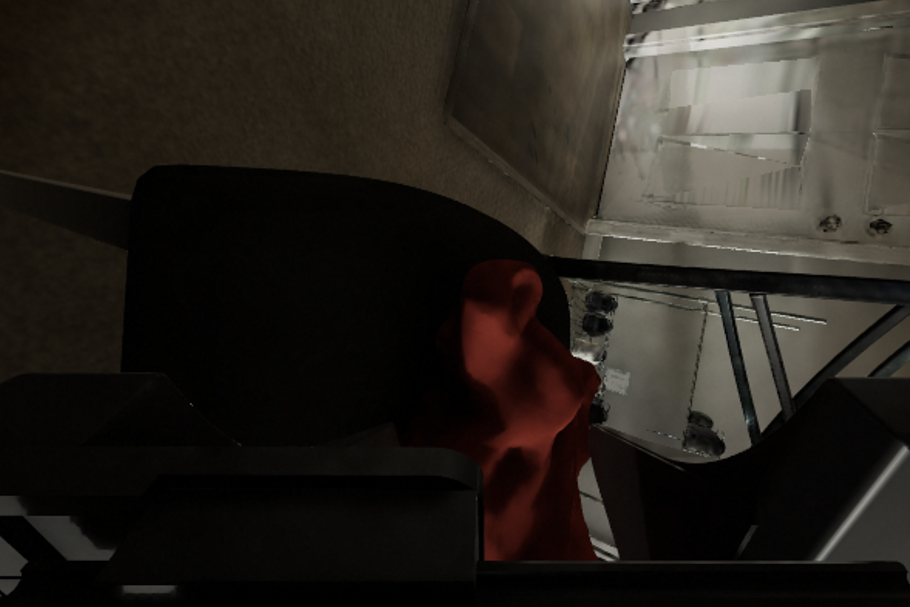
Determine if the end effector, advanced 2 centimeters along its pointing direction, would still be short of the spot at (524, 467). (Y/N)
Y
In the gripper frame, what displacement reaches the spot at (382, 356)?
left 5.9 centimeters, down 1.4 centimeters, forward 6.1 centimeters
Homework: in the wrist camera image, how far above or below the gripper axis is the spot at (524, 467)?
down 7.2 centimeters
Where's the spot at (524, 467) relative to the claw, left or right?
right
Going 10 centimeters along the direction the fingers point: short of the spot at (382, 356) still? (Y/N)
N
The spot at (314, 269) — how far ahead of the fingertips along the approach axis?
about 4.9 centimeters
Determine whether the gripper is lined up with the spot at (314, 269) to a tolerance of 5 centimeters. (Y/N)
N
